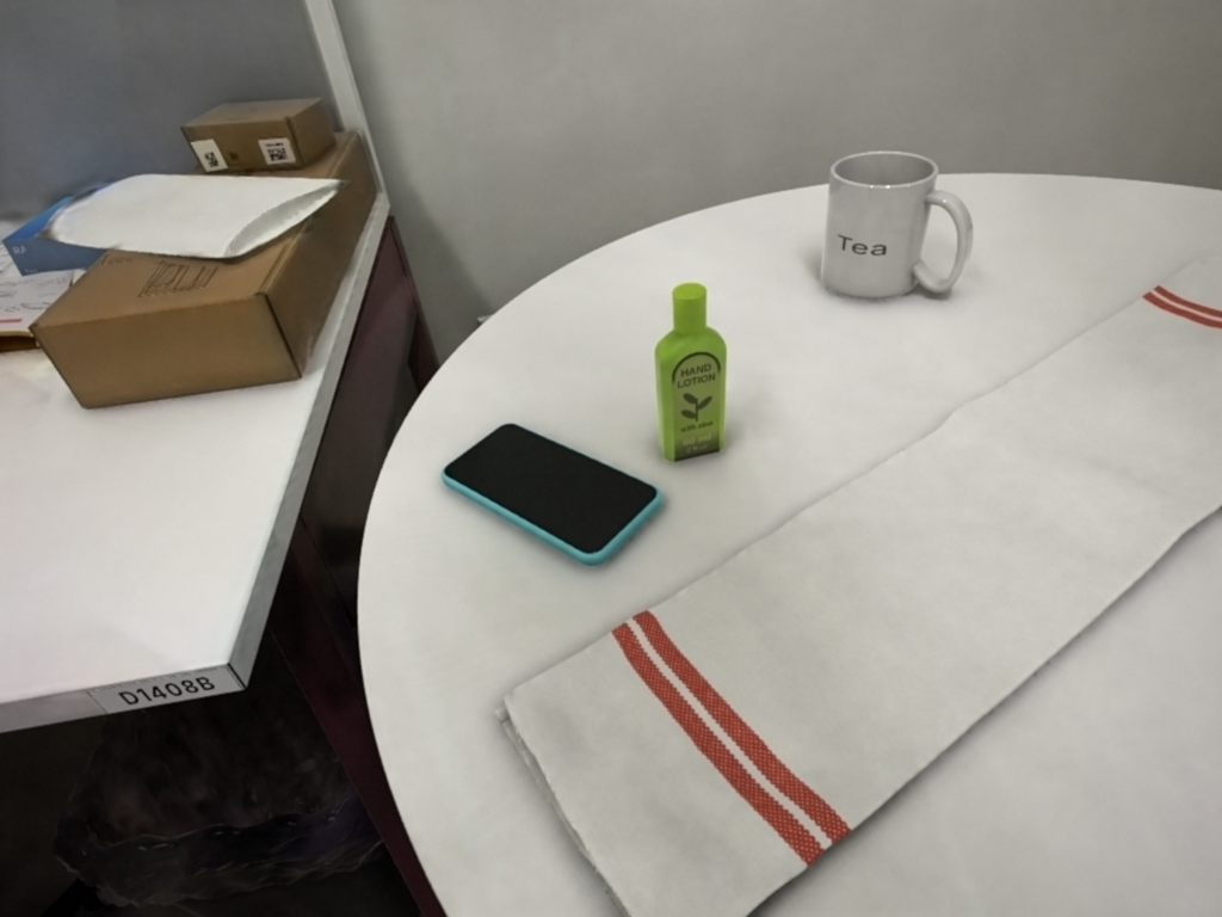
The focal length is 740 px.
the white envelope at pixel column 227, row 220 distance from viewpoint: 64.3cm
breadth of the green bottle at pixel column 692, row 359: 4.3cm
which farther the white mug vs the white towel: the white mug
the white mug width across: 11.3cm
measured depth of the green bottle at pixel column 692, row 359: 43.7cm
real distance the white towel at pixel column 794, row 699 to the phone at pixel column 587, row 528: 15.2cm
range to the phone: 43.4cm
